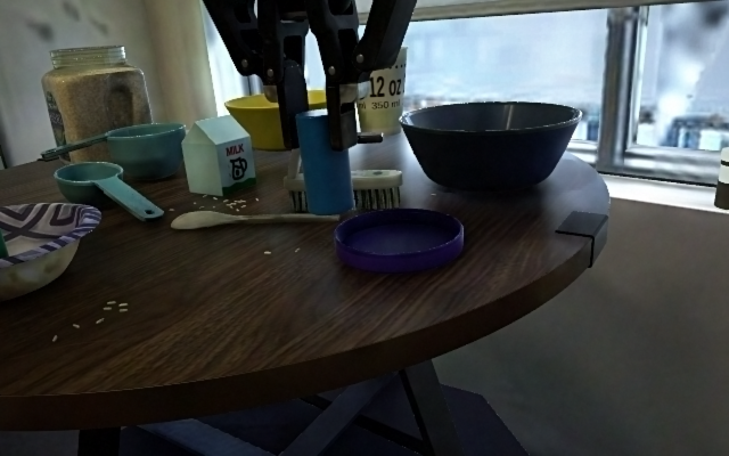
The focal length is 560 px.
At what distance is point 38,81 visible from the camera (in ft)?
5.97

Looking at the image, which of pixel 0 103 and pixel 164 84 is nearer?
pixel 0 103

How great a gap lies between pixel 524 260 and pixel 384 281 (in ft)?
0.32

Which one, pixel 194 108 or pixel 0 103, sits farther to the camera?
pixel 194 108

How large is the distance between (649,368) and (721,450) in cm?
19.7

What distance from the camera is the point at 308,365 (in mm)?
285

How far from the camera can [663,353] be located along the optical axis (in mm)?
1129

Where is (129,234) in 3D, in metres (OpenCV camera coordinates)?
(-0.204, 0.005, 0.485)

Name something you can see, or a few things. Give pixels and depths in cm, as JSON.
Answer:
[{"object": "purple lid", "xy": [398, 249], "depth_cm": 40.5}, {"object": "dark blue bowl", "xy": [473, 146], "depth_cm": 48.3}, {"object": "scrub brush", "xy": [388, 176], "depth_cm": 49.1}, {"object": "small teal measuring cup", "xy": [105, 185], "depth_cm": 53.7}, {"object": "white box", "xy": [232, 171], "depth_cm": 57.9}, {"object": "blue cylinder", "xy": [318, 180], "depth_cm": 33.1}]

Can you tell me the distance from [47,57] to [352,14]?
188.4 cm

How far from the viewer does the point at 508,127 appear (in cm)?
61.8

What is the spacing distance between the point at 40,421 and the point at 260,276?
0.500ft

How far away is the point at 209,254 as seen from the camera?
428 millimetres

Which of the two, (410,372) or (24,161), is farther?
(24,161)

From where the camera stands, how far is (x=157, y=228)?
1.621 feet

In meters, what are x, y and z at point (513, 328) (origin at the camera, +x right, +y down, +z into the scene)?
(0.362, 0.245, 1.363)

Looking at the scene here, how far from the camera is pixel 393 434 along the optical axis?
2.832ft

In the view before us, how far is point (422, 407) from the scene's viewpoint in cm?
56.9
